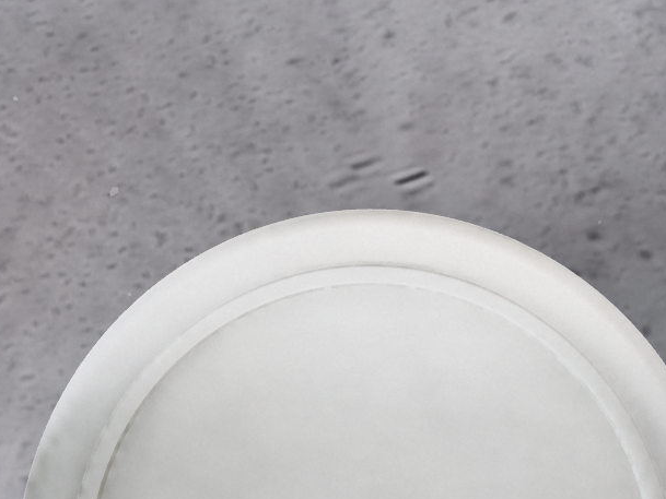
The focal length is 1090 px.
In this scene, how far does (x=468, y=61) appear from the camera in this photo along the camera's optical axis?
221 millimetres

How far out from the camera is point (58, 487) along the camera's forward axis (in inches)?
4.54

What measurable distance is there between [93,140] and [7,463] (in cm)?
6.6

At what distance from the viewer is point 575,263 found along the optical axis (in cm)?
21.3

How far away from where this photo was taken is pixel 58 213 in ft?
0.723

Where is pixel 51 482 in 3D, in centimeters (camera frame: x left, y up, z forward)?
(3.0, -2.5, 11.5)

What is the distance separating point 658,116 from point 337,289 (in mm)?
123

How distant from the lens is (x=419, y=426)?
0.114 m

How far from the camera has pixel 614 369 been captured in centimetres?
11.4

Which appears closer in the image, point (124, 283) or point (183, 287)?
point (183, 287)

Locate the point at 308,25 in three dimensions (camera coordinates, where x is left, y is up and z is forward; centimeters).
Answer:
(0.5, 4.6, 22.4)

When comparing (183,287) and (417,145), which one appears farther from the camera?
(417,145)

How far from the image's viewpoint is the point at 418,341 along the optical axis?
0.115m

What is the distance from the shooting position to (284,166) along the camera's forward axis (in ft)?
0.720

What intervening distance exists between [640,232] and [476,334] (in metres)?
0.109

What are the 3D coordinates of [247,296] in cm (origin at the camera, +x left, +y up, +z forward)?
(0.9, -0.5, 11.6)

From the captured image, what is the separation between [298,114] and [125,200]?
3.9 cm

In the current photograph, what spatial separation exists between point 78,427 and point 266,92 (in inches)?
4.67

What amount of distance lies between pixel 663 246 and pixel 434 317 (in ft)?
0.364

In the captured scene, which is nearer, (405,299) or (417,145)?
(405,299)

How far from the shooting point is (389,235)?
0.118 metres
